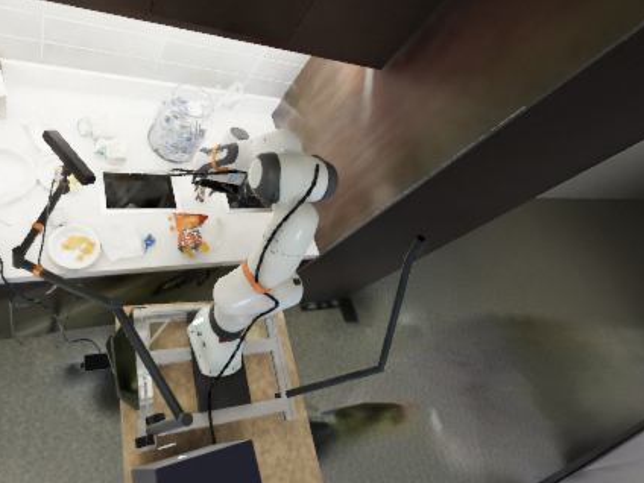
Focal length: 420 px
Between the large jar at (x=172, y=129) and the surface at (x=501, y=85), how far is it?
1.00 metres
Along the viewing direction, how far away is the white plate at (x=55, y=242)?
1.14 metres
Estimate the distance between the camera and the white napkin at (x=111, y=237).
1.26 metres
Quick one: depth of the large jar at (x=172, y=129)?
1.38 metres
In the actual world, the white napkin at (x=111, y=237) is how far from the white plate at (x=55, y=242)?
0.17 metres
